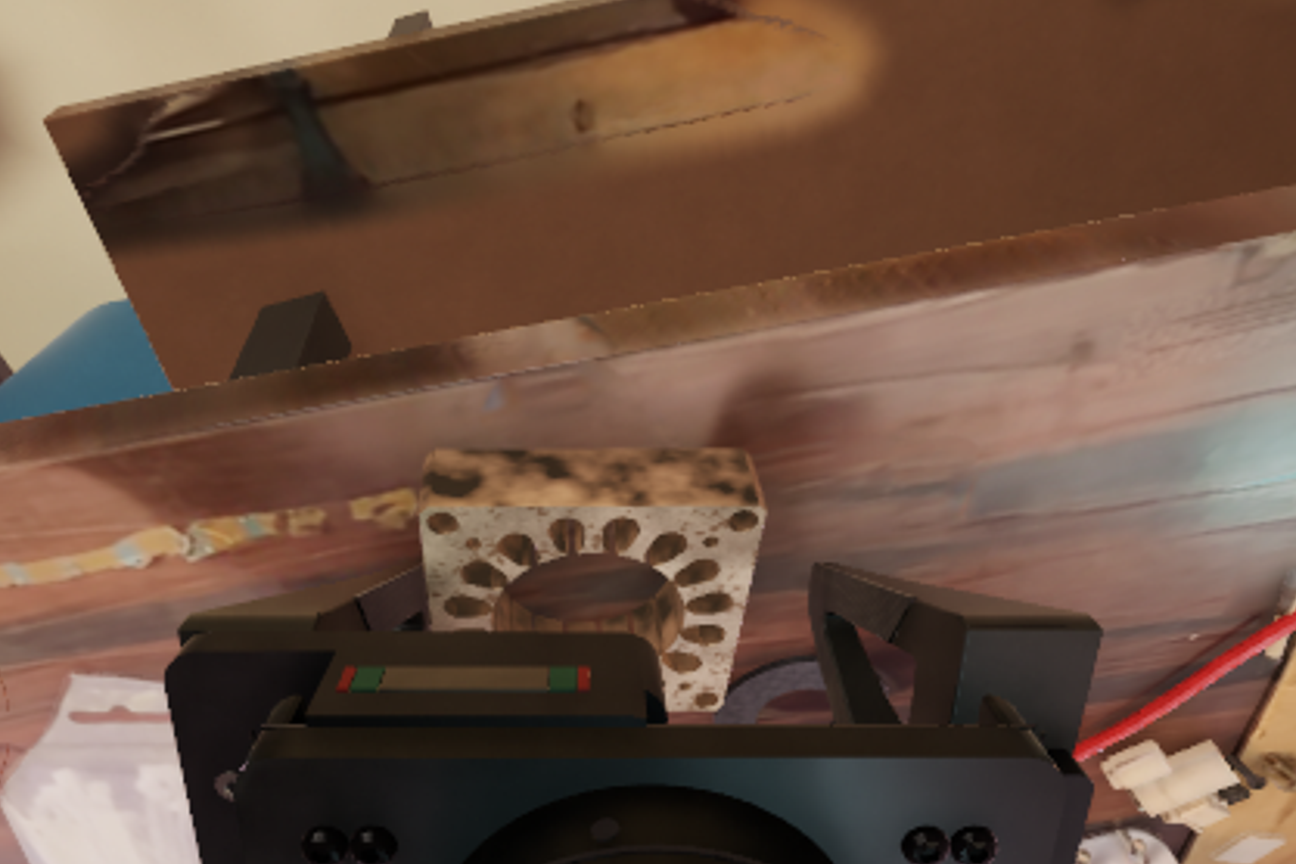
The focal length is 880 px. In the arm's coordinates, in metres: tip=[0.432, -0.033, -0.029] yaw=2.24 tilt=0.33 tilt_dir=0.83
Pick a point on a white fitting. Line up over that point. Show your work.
White fitting: at (1182, 787)
Going straight down, the gripper lands at: (617, 553)
Gap right in the picture ≈ 0.185 m
Gap up in the picture ≈ -0.105 m
Picture right, in the arm's axes = (cos(yaw), sin(yaw)) = (cos(2.24), sin(2.24)) = (-0.620, 0.784)
Picture up, in the arm's axes = (-sin(yaw), cos(yaw)) = (-0.784, -0.620)
Move = gap right × picture right + gap up × picture up = 0.185 × (-0.620, 0.784) + (-0.105) × (-0.784, -0.620) = (-0.032, 0.210) m
Target = tip + move = (0.432, -0.033) + (-0.032, 0.210) = (0.400, 0.177) m
Length of the move = √((-0.032)² + 0.210²) = 0.212 m
Lined up before the move (within 0.02 m)? 0.212 ≥ 0.02, so no
